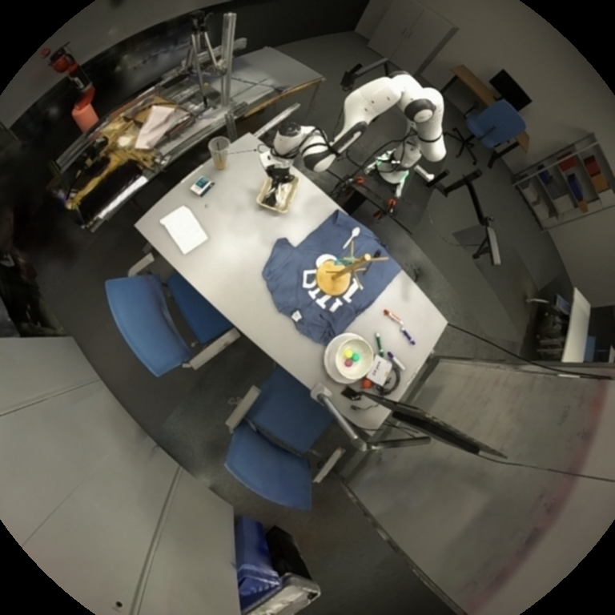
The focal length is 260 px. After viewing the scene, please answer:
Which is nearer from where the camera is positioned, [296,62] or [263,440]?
[263,440]

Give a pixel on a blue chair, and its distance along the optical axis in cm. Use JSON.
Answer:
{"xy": [292, 399], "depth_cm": 135.3}

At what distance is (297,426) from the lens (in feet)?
4.41

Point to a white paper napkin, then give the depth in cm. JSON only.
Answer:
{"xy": [185, 219], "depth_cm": 101.6}

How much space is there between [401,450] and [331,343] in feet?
3.69

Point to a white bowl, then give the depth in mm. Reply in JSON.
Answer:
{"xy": [366, 363], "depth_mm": 1123}

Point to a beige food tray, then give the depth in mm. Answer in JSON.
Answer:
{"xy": [295, 186], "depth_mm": 1125}

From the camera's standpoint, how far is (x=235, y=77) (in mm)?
1161

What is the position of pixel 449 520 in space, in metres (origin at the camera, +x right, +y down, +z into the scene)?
(0.727, 1.088, 0.852)

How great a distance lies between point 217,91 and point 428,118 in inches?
50.66

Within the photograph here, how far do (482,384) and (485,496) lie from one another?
2.521 ft

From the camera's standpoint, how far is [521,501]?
24.55 inches

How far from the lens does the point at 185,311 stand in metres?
1.25

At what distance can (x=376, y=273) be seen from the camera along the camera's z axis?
4.023 feet

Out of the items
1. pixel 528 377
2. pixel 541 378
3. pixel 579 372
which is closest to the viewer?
pixel 579 372

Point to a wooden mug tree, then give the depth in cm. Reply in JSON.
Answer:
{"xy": [333, 280], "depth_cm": 115.1}

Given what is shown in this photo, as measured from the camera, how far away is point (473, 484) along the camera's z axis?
91.7 centimetres

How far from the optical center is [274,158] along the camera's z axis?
82.0 cm

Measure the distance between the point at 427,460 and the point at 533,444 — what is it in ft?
2.28

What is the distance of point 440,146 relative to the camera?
815 millimetres

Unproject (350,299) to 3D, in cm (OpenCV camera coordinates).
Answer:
(19.7, -3.5, 117.2)

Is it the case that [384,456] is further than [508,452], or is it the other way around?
[384,456]
